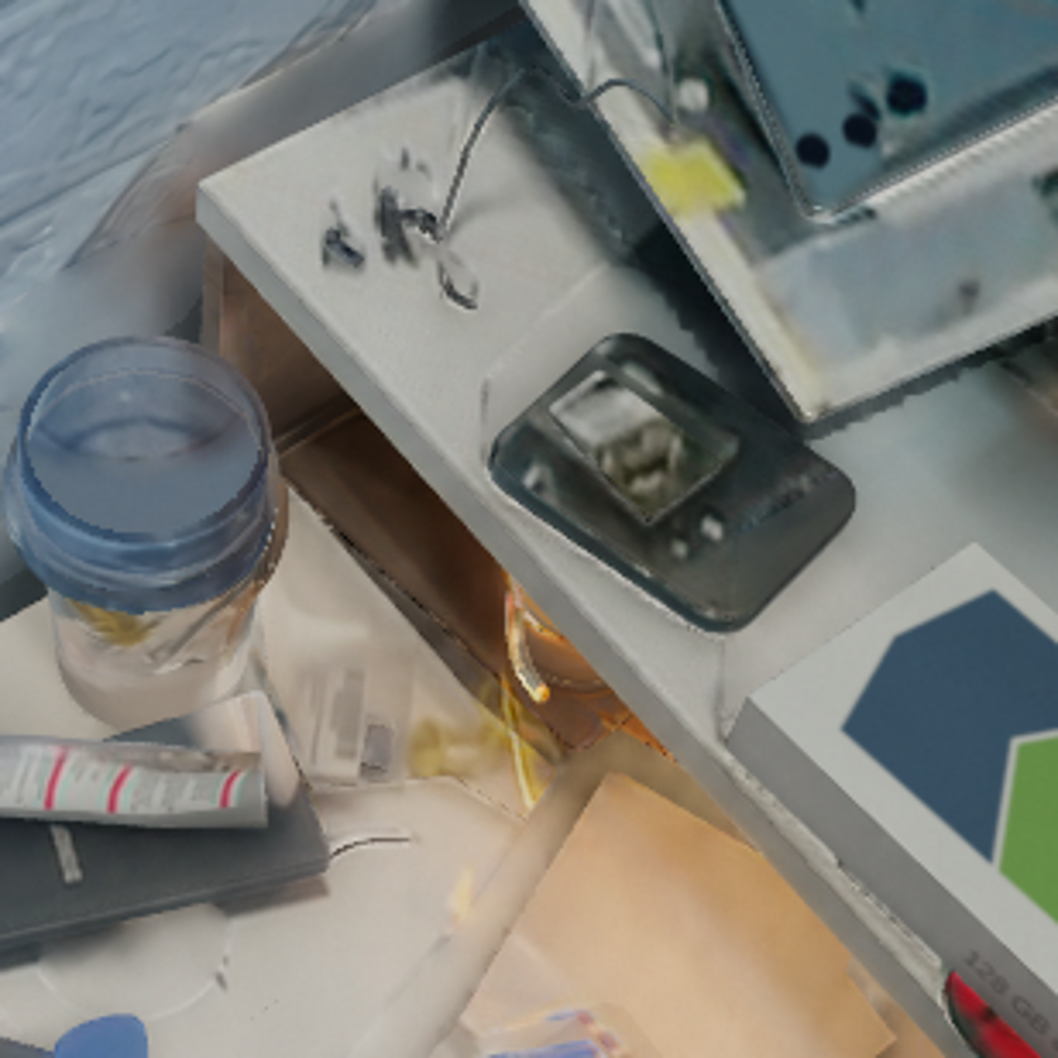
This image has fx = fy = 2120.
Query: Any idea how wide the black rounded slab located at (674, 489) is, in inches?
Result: 3.4
